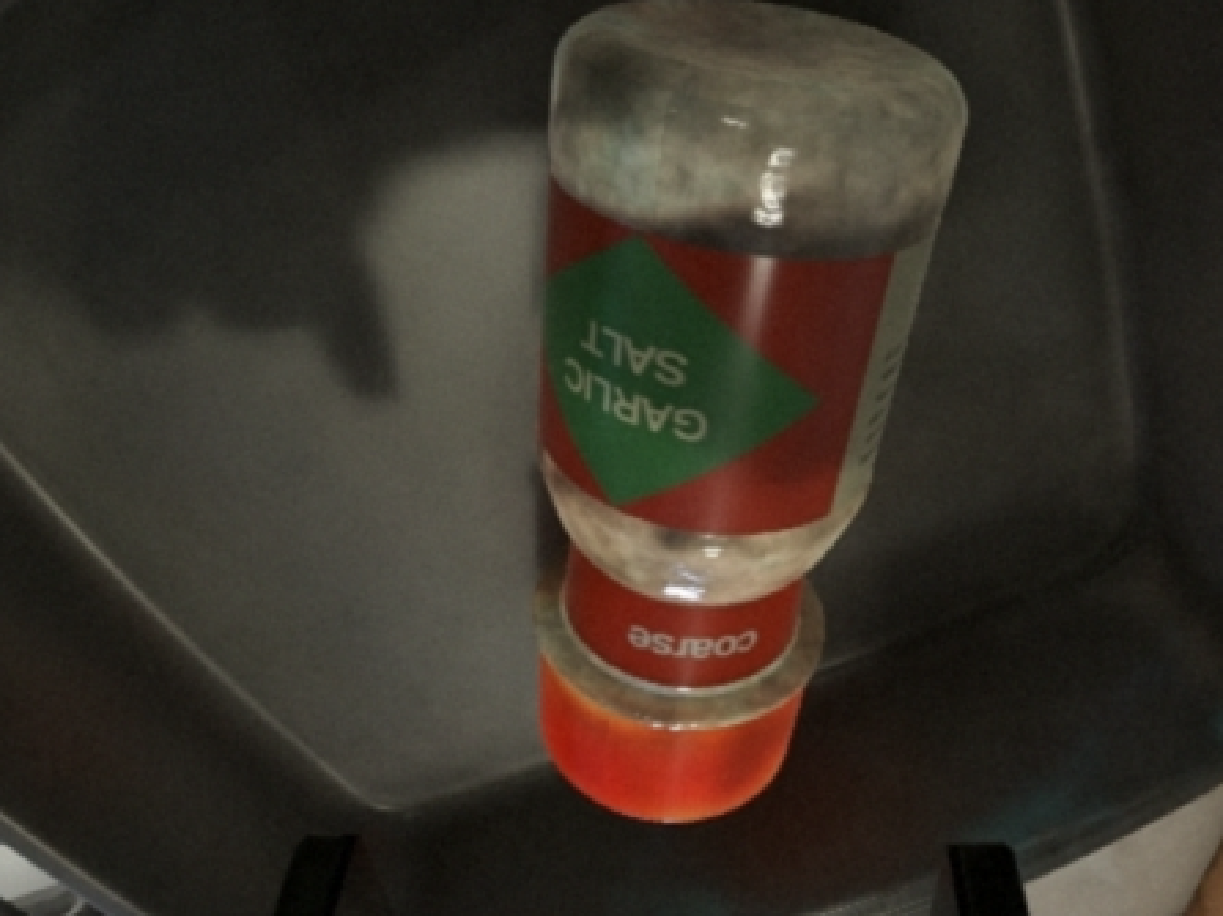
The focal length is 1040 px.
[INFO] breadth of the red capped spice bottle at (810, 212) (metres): 0.041
